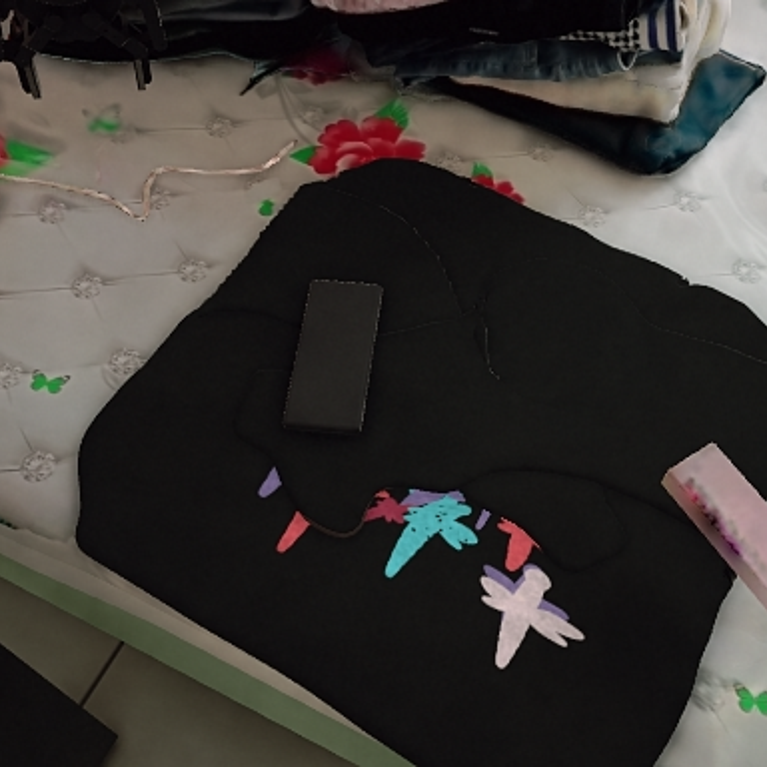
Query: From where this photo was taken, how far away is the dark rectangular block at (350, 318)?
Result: 92.4 cm
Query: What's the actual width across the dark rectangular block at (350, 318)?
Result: 7.1 cm
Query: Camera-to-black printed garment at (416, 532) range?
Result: 82.6 cm
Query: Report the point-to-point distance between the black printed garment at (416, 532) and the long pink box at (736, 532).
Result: 26.7 cm
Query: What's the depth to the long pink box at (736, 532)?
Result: 72.9 cm
